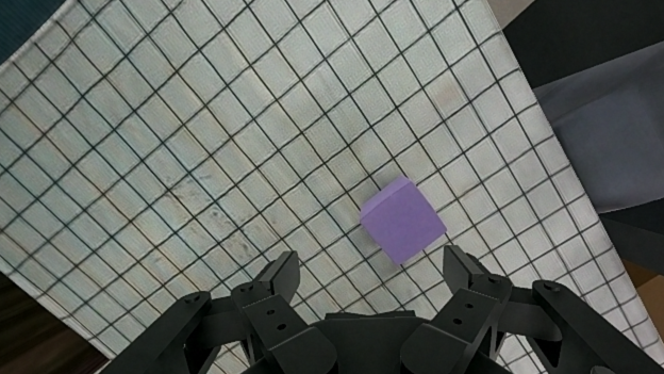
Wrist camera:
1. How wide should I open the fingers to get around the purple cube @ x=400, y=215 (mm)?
I'd estimate 70mm.
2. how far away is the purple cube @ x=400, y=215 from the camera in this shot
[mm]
262mm from the camera.
